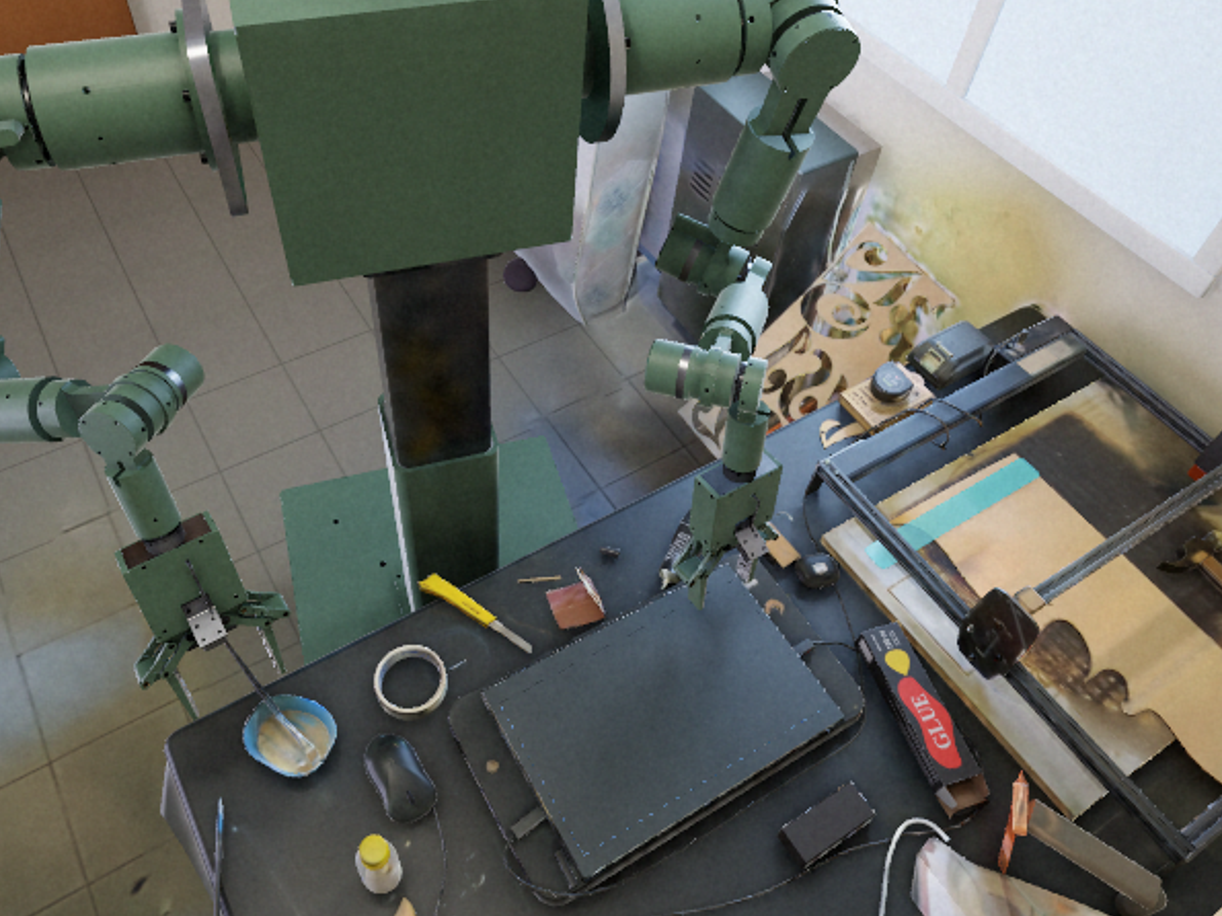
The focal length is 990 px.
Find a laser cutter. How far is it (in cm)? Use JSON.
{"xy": [999, 615], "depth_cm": 116.5}
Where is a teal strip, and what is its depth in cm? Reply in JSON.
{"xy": [972, 502], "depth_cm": 142.2}
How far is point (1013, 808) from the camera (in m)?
1.096
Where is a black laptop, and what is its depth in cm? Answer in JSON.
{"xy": [672, 728], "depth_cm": 116.5}
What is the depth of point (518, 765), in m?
1.149
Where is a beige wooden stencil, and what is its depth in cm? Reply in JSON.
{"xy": [845, 362], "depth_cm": 199.7}
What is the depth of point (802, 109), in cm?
105.0
